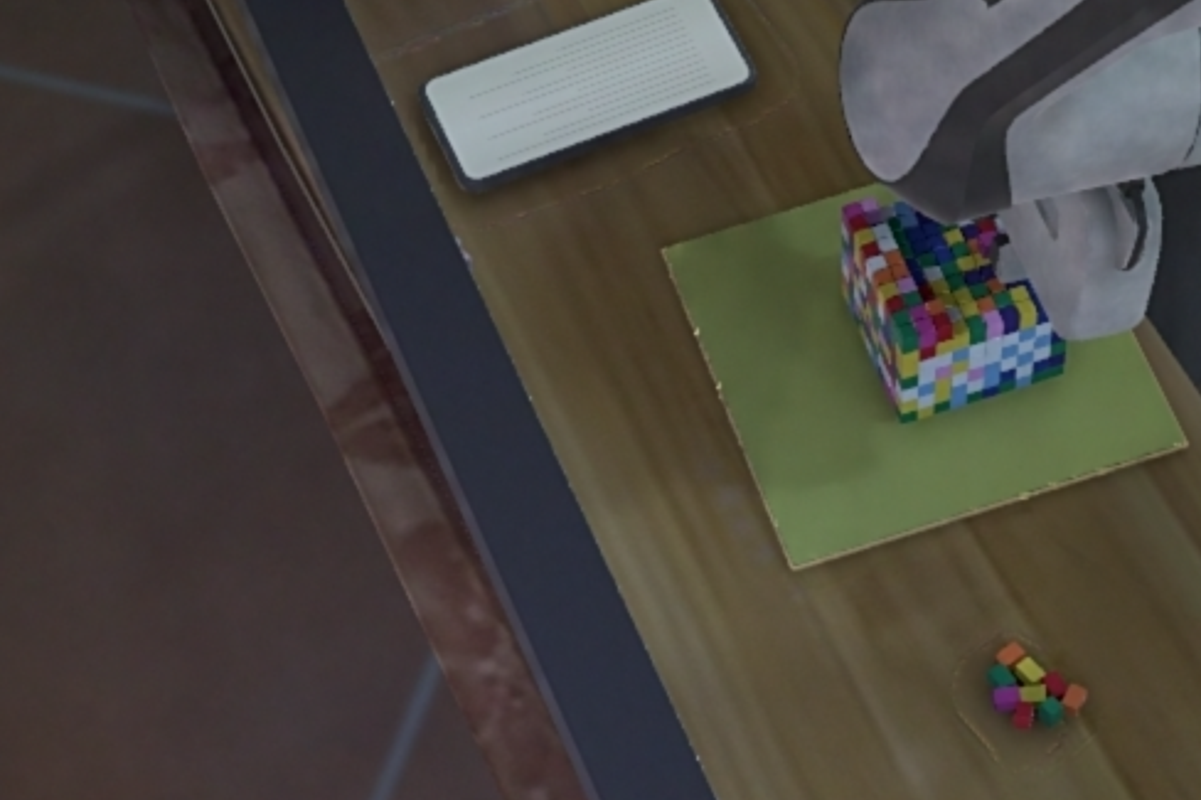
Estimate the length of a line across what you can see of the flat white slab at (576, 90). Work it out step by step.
Actual span ≈ 16.0 cm
Edge pixels: (438, 141), (735, 32)
Apparent span = √((735 - 438)² + (141 - 32)²) = 316 px
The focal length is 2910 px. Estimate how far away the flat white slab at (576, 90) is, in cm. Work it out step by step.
Depth = focal length × actual span / apparent span = 2910 × 16.0 / 316 = 147.3 cm
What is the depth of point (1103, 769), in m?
1.262
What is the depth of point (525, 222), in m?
1.428
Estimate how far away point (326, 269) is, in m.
1.440
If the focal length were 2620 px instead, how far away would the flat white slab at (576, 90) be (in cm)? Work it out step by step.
Depth = focal length × actual span / apparent span = 2620 × 16.0 / 316 = 132.7 cm
